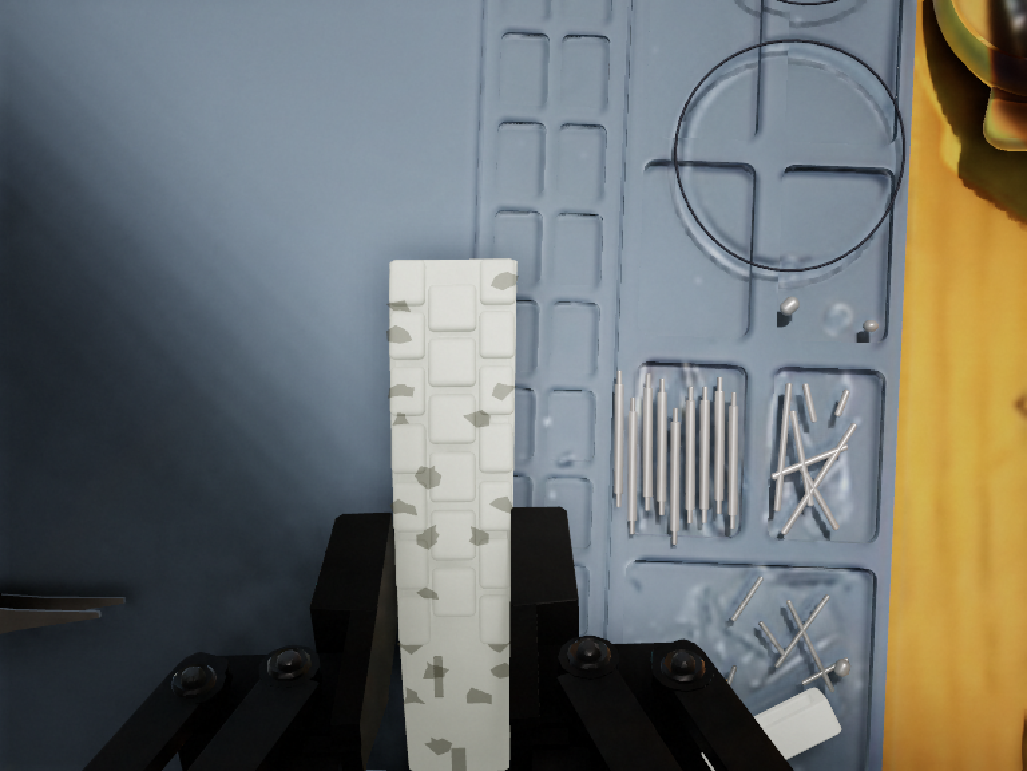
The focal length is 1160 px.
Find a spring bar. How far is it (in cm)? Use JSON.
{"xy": [630, 497], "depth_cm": 16.9}
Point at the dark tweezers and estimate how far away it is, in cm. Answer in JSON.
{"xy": [32, 607], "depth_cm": 17.0}
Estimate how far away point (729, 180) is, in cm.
17.2
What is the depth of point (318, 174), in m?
0.170
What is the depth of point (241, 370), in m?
0.171
